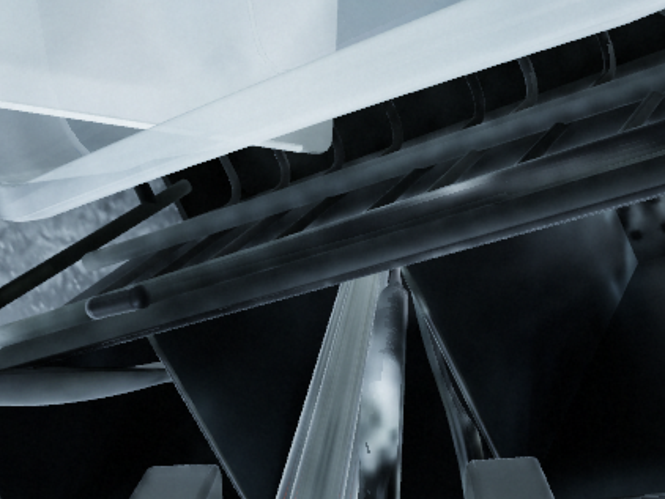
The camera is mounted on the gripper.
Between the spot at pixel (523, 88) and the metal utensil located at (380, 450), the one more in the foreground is the metal utensil located at (380, 450).
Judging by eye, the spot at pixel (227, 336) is 254 mm from the camera.
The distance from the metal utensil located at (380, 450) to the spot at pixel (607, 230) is 191 mm.
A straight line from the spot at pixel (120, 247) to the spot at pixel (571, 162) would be 172 mm long.
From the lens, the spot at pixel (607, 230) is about 272 mm away.
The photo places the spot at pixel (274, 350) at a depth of 267 mm.
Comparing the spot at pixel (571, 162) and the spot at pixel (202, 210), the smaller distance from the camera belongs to the spot at pixel (571, 162).
